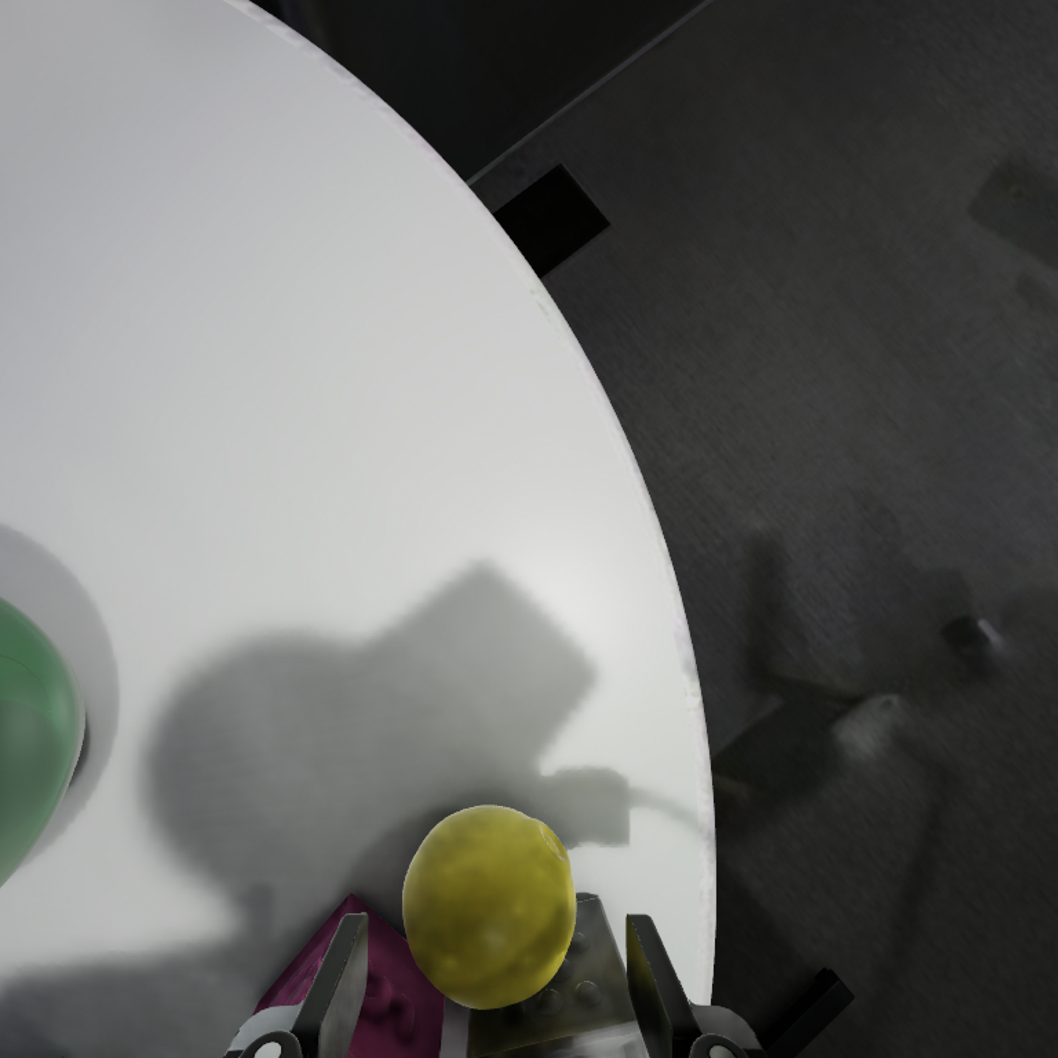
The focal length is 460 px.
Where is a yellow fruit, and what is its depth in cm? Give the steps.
Position in the image: (493, 916)
Opposite edges: (402, 907), (575, 907)
Size in the image = 575 − 402 = 173 px
Physical size ≈ 5.7 cm
Distance = focal length × physical size / size in the image = 460 × 5.7 / 173 = 15.2 cm
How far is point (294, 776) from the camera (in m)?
0.193
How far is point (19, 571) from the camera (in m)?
0.197
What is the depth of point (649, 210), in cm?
135.7
